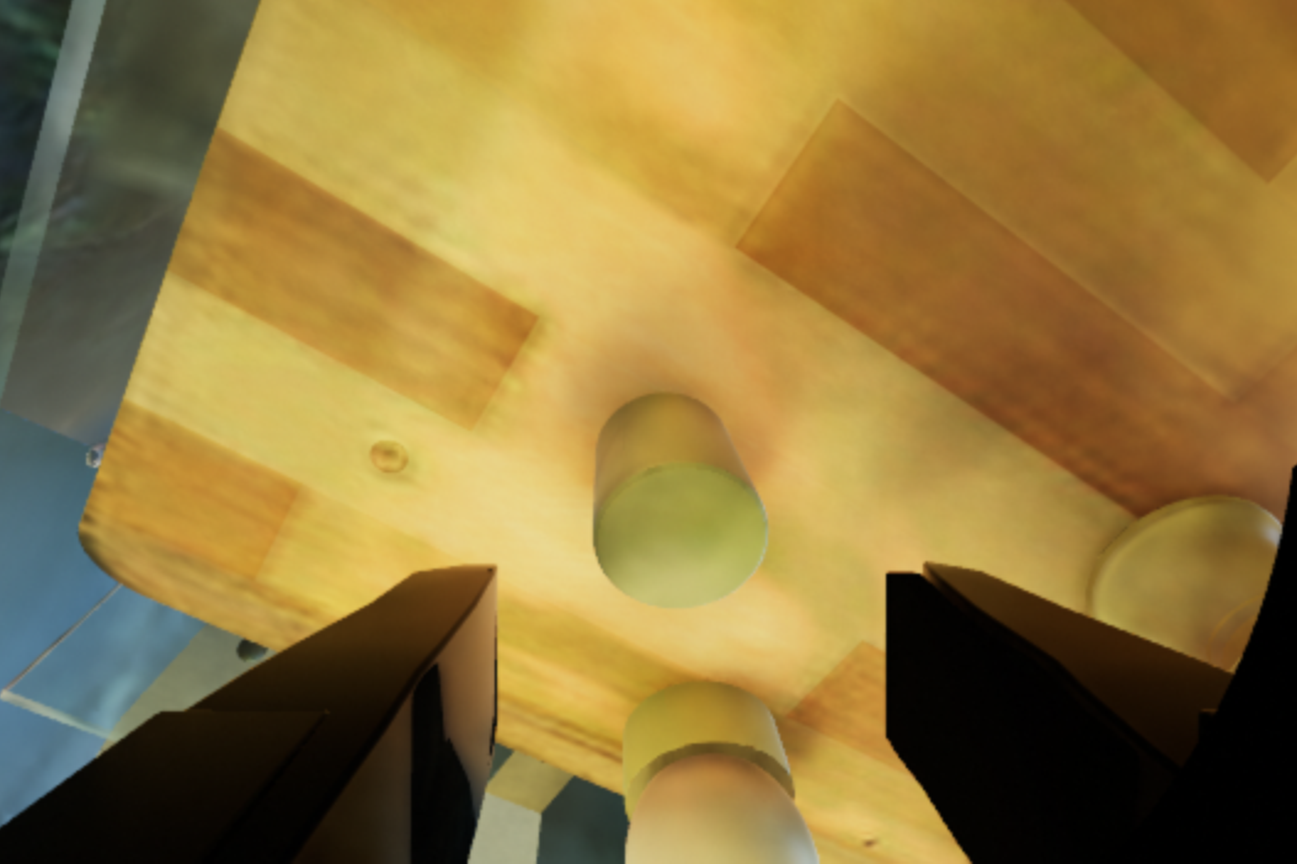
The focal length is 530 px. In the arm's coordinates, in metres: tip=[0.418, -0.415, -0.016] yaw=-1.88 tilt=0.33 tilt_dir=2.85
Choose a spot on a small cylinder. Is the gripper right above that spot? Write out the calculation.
Small cylinder: at (665, 518)
Where the gripper would land: (674, 566)
Offset right in the image ≈ -0.002 m
Offset up in the image ≈ 0.009 m
Image right, in the arm's axes = (cos(yaw), sin(yaw)) = (cos(-1.88), sin(-1.88)) = (-0.304, -0.953)
Image up, in the arm's axes = (-sin(yaw), cos(yaw)) = (0.953, -0.304)
Move = offset right × image right + offset up × image up = -0.002 × (-0.304, -0.953) + 0.009 × (0.953, -0.304) = (0.009, -0.001) m
Target = tip + move = (0.418, -0.415) + (0.009, -0.001) = (0.427, -0.416) m
Distance to move = √(0.009² + (-0.001)²) = 0.009 m
Lined up (within 0.02 m)? 0.009 < 0.02, so yes
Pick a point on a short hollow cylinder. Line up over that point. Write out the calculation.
Short hollow cylinder: at (673, 734)
Where the gripper would land: (674, 566)
Offset right in the image ≈ 0.005 m
Offset up in the image ≈ -0.061 m
Image right, in the arm's axes = (cos(yaw), sin(yaw)) = (cos(-1.88), sin(-1.88)) = (-0.304, -0.953)
Image up, in the arm's axes = (-sin(yaw), cos(yaw)) = (0.953, -0.304)
Move = offset right × image right + offset up × image up = 0.005 × (-0.304, -0.953) + (-0.061) × (0.953, -0.304) = (-0.060, 0.014) m
Target = tip + move = (0.418, -0.415) + (-0.060, 0.014) = (0.358, -0.401) m
Distance to move = √((-0.060)² + 0.014²) = 0.062 m
Lined up before the move (within 0.02 m)? 0.062 ≥ 0.02, so no
